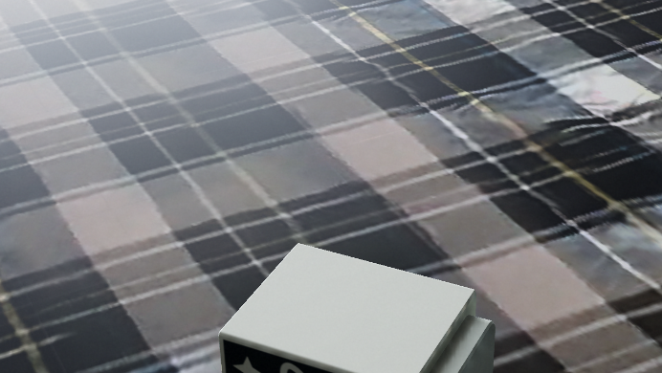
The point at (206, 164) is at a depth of 34.3 cm.
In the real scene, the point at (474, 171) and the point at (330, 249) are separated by 4.9 cm, point to point.
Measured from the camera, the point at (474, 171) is 33.7 cm away.
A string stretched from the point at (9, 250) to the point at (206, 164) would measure 5.7 cm.
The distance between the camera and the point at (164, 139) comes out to 35.5 cm.
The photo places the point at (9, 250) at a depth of 31.3 cm.
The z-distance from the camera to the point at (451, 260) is 30.5 cm.
